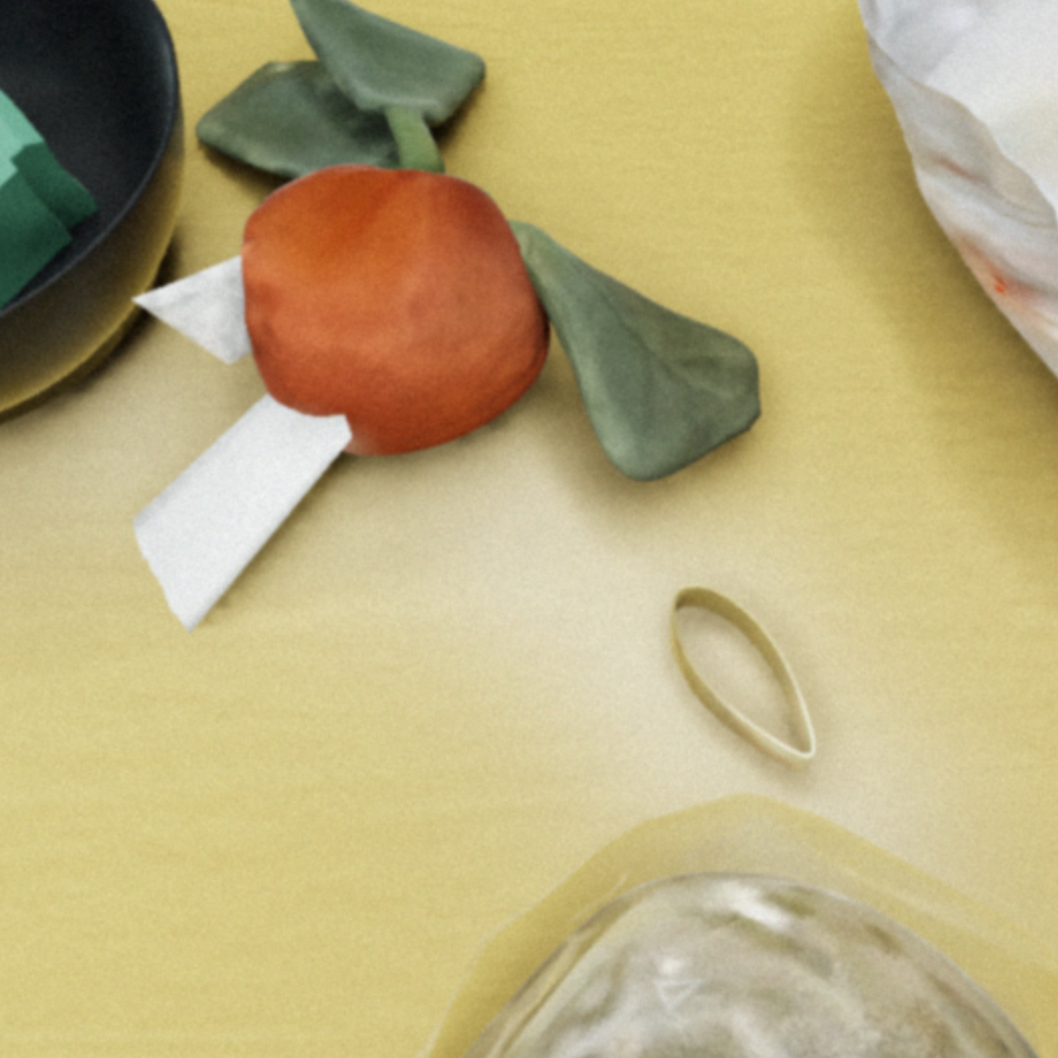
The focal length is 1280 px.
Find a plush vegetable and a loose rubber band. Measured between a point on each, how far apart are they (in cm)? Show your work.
Plush vegetable: pixel (423, 328), depth ≈ 30.6 cm
Loose rubber band: pixel (739, 725), depth ≈ 31.2 cm
Difference across the image ≈ 12.2 cm
Depth difference = 31.2 - 30.6 = 0.6 cm
Distance = √(difference across the image² + depth difference²) = √(12.2² + 0.6²) = 12.2 cm
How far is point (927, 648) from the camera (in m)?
0.334
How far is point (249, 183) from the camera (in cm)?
40.4
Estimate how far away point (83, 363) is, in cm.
35.6
